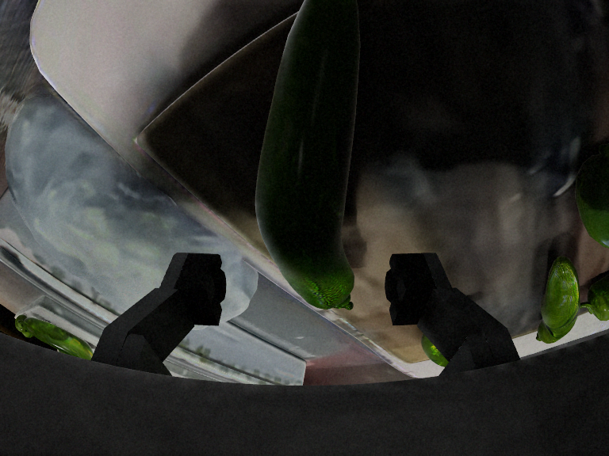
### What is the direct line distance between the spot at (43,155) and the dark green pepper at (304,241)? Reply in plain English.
~16.5 cm

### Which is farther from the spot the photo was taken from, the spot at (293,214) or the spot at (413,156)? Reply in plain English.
The spot at (413,156) is the farther one.

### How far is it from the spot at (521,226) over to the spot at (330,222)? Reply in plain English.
Best guess: 12.8 cm.

